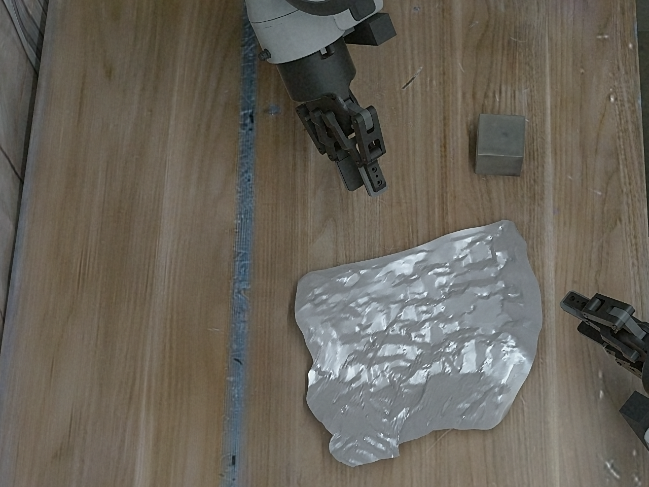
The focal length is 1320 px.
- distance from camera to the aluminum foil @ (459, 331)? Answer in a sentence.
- From the lens, the aluminum foil @ (459, 331) is about 147 centimeters away.
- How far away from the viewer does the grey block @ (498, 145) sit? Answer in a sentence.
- The distance from the camera to the grey block @ (498, 145) is 151 centimeters.
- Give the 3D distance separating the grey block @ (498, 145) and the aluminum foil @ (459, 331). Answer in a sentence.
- The Euclidean distance from the grey block @ (498, 145) to the aluminum foil @ (459, 331) measures 22 centimeters.
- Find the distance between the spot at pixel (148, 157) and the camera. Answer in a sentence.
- Looking through the camera, the spot at pixel (148, 157) is about 159 centimeters away.
